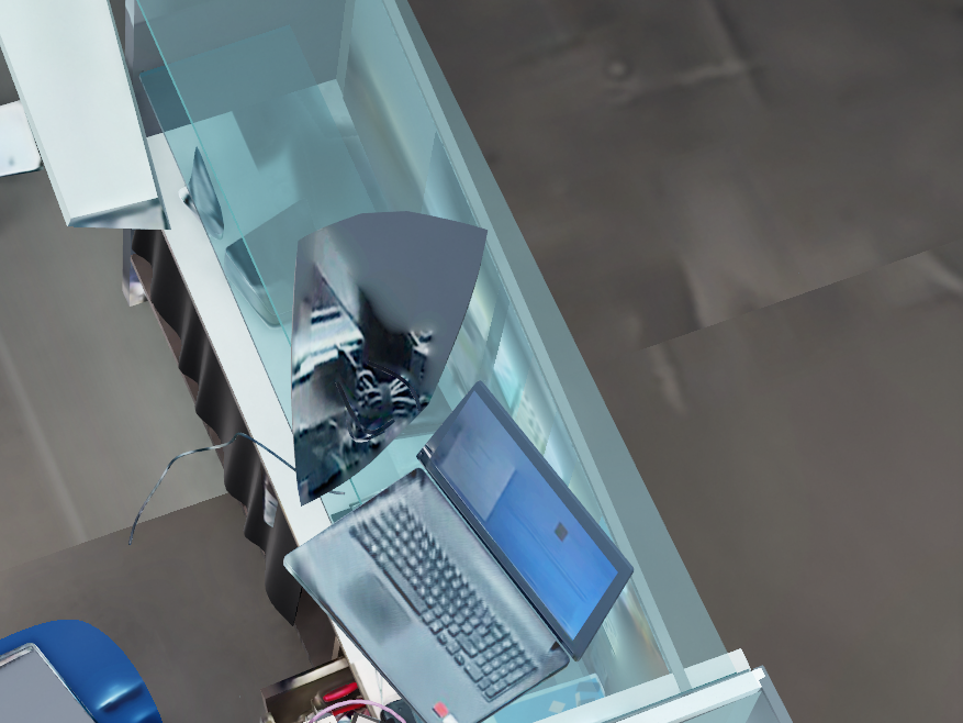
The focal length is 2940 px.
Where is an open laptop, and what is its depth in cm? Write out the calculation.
Location: (436, 593)
Edge pixels: (369, 661), (567, 485)
Size in pixels = √((567 − 369)² + (661 − 485)²) = 265 px
Real size ≈ 41.0 cm
Depth = focal length × real size ÷ size in pixels = 2940 × 41.0 ÷ 265 = 454.9 cm
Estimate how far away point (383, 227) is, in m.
4.628
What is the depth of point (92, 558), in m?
5.633
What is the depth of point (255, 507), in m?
5.237
